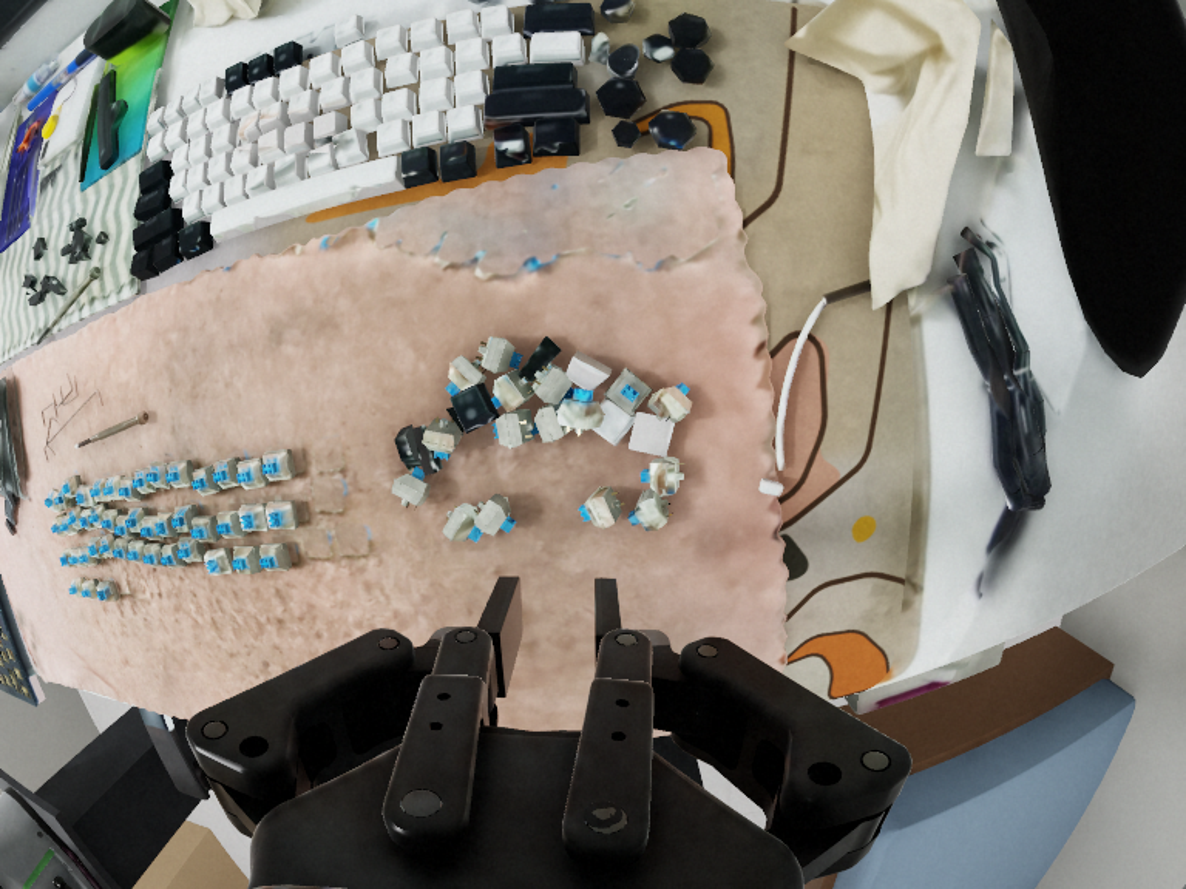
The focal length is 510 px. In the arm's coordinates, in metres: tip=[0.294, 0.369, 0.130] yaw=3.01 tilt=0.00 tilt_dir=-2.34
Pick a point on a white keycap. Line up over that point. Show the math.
White keycap: at (590, 377)
Spot straight below the gripper: (568, 534)
Offset right in the image: about 0.010 m
Offset up in the image: about 0.071 m
Image right, in the arm's axes = (cos(yaw), sin(yaw)) = (cos(3.01), sin(3.01)) = (-0.991, 0.131)
Image up, in the arm's axes = (-sin(yaw), cos(yaw)) = (-0.131, -0.991)
Move = offset right * image right + offset up * image up = 0.010 * (-0.991, 0.131) + 0.071 * (-0.131, -0.991) = (-0.019, -0.069) m
Target = tip + move = (0.294, 0.369) + (-0.019, -0.069) = (0.275, 0.300) m
Distance to move = sqrt((-0.019)^2 + (-0.069)^2) = 0.072 m
Lined up to begin with (within 0.02 m)? 0.072 >= 0.02, so no
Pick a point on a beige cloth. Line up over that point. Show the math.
Beige cloth: at (933, 82)
Spot straight below the gripper: (568, 534)
Offset right in the image: about 0.143 m
Offset up in the image: about 0.198 m
Image right, in the arm's axes = (cos(yaw), sin(yaw)) = (cos(3.01), sin(3.01)) = (-0.991, 0.131)
Image up, in the arm's axes = (-sin(yaw), cos(yaw)) = (-0.131, -0.991)
Move = offset right * image right + offset up * image up = 0.143 * (-0.991, 0.131) + 0.198 * (-0.131, -0.991) = (-0.168, -0.177) m
Target = tip + move = (0.294, 0.369) + (-0.168, -0.177) = (0.126, 0.192) m
Distance to move = sqrt((-0.168)^2 + (-0.177)^2) = 0.244 m
Lined up to begin with (within 0.02 m)? 0.244 >= 0.02, so no
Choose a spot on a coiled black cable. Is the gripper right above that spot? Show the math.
Coiled black cable: at (996, 406)
Spot straight below the gripper: (568, 534)
Offset right in the image: about 0.222 m
Offset up in the image: about 0.065 m
Image right, in the arm's axes = (cos(yaw), sin(yaw)) = (cos(3.01), sin(3.01)) = (-0.991, 0.131)
Image up, in the arm's axes = (-sin(yaw), cos(yaw)) = (-0.131, -0.991)
Move = offset right * image right + offset up * image up = 0.222 * (-0.991, 0.131) + 0.065 * (-0.131, -0.991) = (-0.229, -0.035) m
Target = tip + move = (0.294, 0.369) + (-0.229, -0.035) = (0.065, 0.334) m
Distance to move = sqrt((-0.229)^2 + (-0.035)^2) = 0.232 m
Lined up (within 0.02 m)? 0.232 >= 0.02, so no
